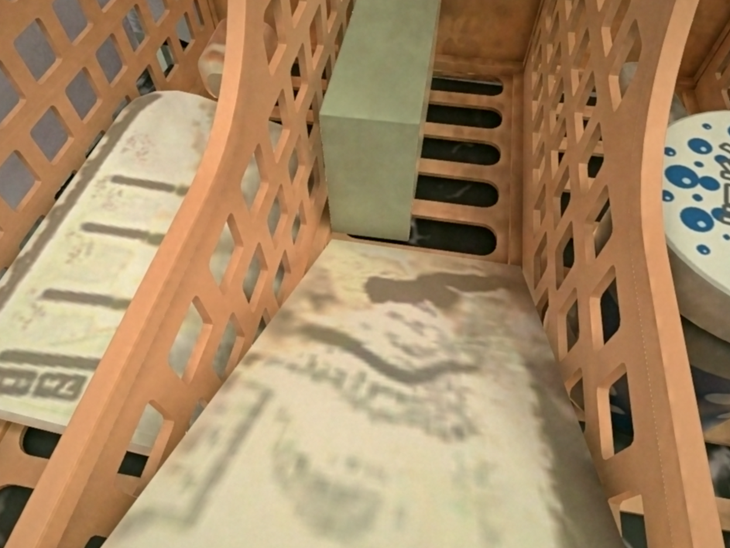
Depth of the green grey box located at (381, 202) from the viewer in centimeters? -> ~17.0 centimetres
From where the camera stands, is the spot at (96, 346) or the spot at (159, 407) closer? -> the spot at (159, 407)
Is the spot at (631, 429) more than 30 centimetres from where the picture was taken? (Y/N) -> N
depth from camera for the spot at (378, 324)
Give it in centimeters. -> ~12.5 centimetres
